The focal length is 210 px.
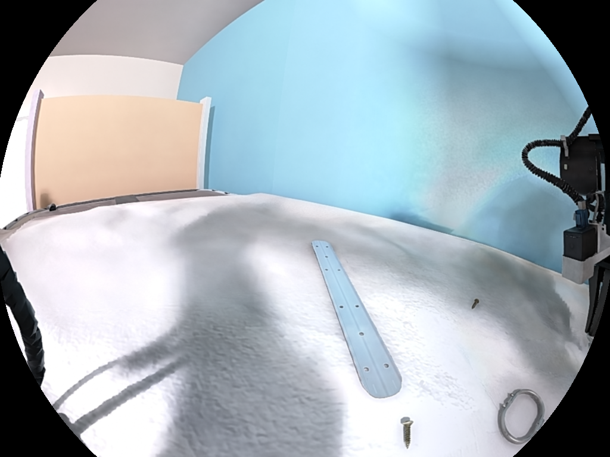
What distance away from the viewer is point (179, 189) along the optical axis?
82.0 cm

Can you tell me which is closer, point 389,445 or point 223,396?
point 389,445

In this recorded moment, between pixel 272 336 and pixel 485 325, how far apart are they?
8.98 inches

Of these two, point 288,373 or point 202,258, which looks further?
point 202,258

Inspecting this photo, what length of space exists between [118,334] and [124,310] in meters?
0.034

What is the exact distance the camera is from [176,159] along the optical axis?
30.28 inches

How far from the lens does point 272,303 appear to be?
0.202 metres

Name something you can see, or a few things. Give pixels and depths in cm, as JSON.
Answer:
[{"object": "silver metal bar", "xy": [369, 355], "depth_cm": 13.7}]

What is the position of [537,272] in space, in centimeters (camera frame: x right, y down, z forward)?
(43.2, 8.3, 21.8)

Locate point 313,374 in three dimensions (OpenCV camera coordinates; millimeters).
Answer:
(6, 100, 123)

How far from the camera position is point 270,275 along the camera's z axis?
0.847 ft

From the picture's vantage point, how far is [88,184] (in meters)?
0.484

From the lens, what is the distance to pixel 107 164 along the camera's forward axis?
20.93 inches

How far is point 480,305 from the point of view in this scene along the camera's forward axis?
191mm

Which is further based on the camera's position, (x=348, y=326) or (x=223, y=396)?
(x=348, y=326)

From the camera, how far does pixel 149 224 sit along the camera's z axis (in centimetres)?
32.4

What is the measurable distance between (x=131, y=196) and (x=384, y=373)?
2.484 feet

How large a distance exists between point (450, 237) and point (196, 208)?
540mm
